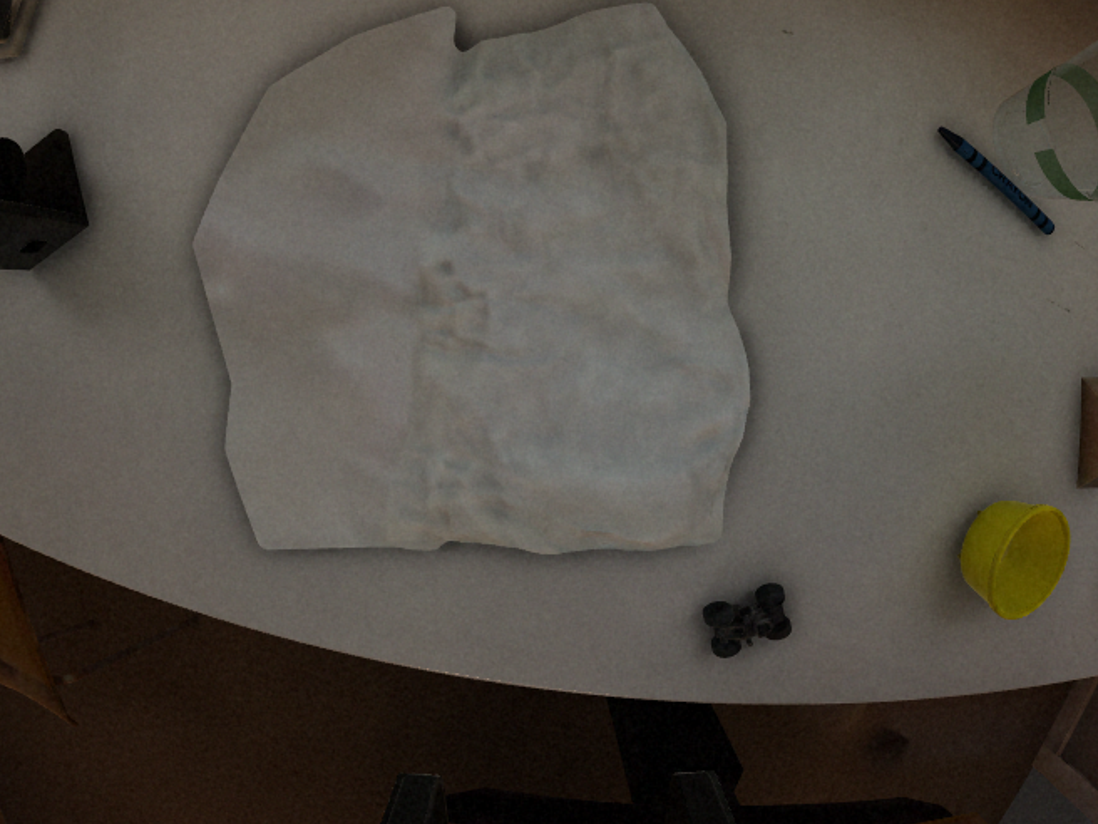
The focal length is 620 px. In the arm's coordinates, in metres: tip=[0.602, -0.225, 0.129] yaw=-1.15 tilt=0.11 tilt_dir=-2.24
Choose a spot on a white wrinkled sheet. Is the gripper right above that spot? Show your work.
White wrinkled sheet: at (526, 226)
Where the gripper would land: (533, 533)
Error right in the image ≈ -0.002 m
Error up in the image ≈ 0.118 m
Image right, in the arm's axes = (cos(yaw), sin(yaw)) = (cos(-1.15), sin(-1.15)) = (0.408, -0.913)
Image up, in the arm's axes = (-sin(yaw), cos(yaw)) = (0.913, 0.408)
Move = error right · image right + error up · image up = -0.002 · (0.408, -0.913) + 0.118 · (0.913, 0.408) = (0.107, 0.050) m
Target = tip + move = (0.602, -0.225) + (0.107, 0.050) = (0.709, -0.175) m
Distance to move = √(0.107² + 0.050²) = 0.118 m
Lined up (within 0.02 m)? 0.118 ≥ 0.02, so no
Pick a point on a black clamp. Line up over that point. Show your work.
Black clamp: at (19, 208)
Where the gripper would land: (533, 533)
Error right in the image ≈ -0.201 m
Error up in the image ≈ 0.133 m
Image right, in the arm's axes = (cos(yaw), sin(yaw)) = (cos(-1.15), sin(-1.15)) = (0.408, -0.913)
Image up, in the arm's axes = (-sin(yaw), cos(yaw)) = (0.913, 0.408)
Move = error right · image right + error up · image up = -0.201 · (0.408, -0.913) + 0.133 · (0.913, 0.408) = (0.039, 0.238) m
Target = tip + move = (0.602, -0.225) + (0.039, 0.238) = (0.641, 0.013) m
Distance to move = √(0.039² + 0.238²) = 0.241 m
Lined up before the move (within 0.02 m)? 0.241 ≥ 0.02, so no
